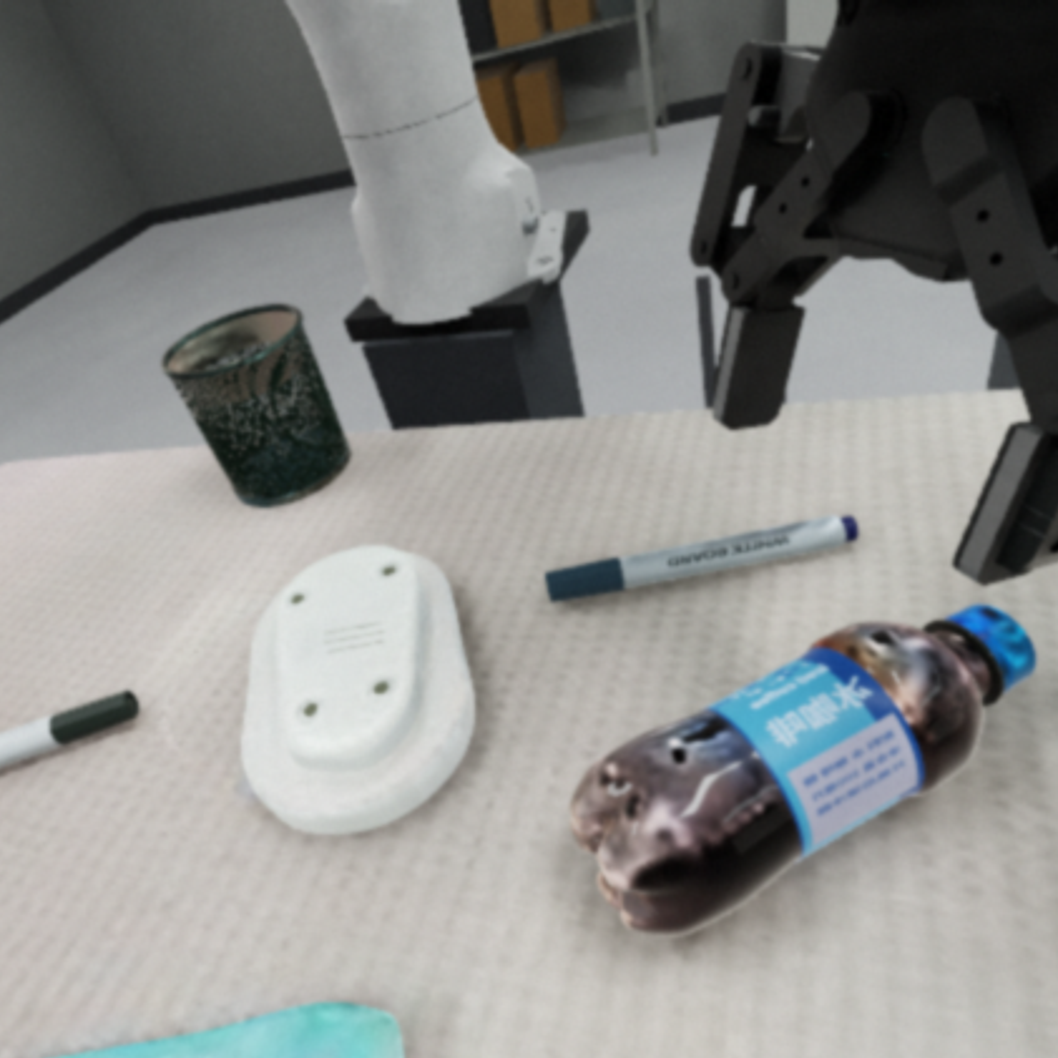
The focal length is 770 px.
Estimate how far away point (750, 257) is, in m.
0.22
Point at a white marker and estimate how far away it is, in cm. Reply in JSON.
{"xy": [644, 569], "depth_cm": 34.9}
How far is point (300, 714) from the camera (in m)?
0.31
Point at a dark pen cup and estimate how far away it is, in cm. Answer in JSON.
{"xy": [310, 466], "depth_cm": 48.4}
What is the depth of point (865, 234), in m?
0.18
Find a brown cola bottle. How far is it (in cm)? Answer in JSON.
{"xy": [823, 725], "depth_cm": 22.4}
